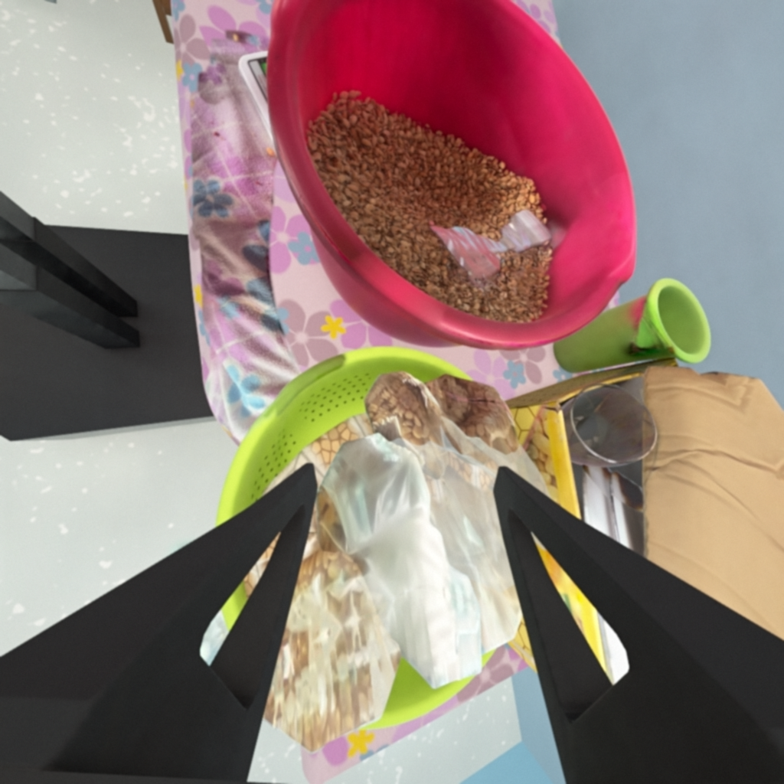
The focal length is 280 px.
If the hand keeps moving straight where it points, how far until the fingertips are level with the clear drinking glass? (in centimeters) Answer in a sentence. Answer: In the gripper's forward direction, the gap from the tips to the clear drinking glass measures 19.2 cm.
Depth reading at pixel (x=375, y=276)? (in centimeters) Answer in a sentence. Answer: Relative to the camera, pixel (x=375, y=276) sits at a depth of 22.0 cm.
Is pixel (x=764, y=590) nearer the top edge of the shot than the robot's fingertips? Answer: No.
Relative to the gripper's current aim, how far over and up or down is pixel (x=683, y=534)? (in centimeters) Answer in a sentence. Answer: The in-plane displacement between the gripper axis and pixel (x=683, y=534) amounts to 26.3 cm to the right and 15.9 cm down.
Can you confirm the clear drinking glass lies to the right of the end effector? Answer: Yes
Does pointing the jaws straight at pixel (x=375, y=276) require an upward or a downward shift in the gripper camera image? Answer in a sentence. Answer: As shown by the wrist cam, the gripper reaches pixel (x=375, y=276) in aim by moving up.
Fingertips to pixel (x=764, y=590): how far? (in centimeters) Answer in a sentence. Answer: Measured from the fingertips, pixel (x=764, y=590) is 37.0 cm away.
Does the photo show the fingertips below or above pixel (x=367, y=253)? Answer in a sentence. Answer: In the photo, the fingertips are below pixel (x=367, y=253).
